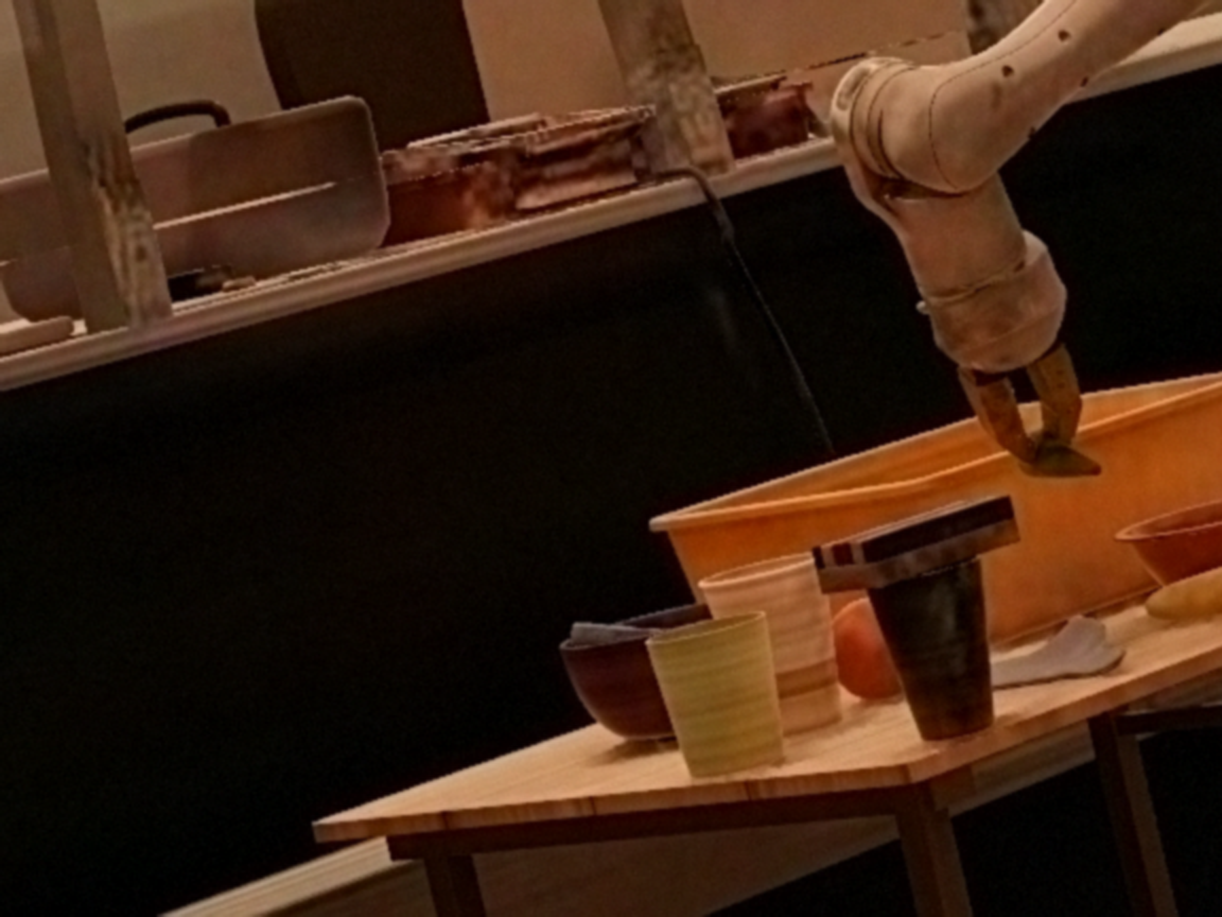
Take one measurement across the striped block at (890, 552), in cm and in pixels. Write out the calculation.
Actual span ≈ 13.8 cm
Edge pixels: (816, 576), (1013, 513)
Span in the image = √((1013 − 816)² + (576 − 513)²) = 207 px
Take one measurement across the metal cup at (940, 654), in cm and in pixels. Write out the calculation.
Actual span ≈ 6.1 cm
Edge pixels: (895, 668), (988, 640)
Span in the image = √((988 − 895)² + (668 − 640)²) = 97 px
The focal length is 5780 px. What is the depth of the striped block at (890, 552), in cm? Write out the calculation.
Depth = focal length × actual span ÷ span in the image = 5780 × 13.8 ÷ 207 = 385.3 cm
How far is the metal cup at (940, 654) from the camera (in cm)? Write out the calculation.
Depth = focal length × actual span ÷ span in the image = 5780 × 6.1 ÷ 97 = 363.5 cm
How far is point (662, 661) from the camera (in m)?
3.73
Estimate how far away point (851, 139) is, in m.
3.88
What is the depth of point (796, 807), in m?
3.73
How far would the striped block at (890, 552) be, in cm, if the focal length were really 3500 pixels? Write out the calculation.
Depth = focal length × actual span ÷ span in the image = 3500 × 13.8 ÷ 207 = 233.3 cm
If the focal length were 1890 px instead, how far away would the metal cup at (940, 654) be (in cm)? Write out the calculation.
Depth = focal length × actual span ÷ span in the image = 1890 × 6.1 ÷ 97 = 118.9 cm
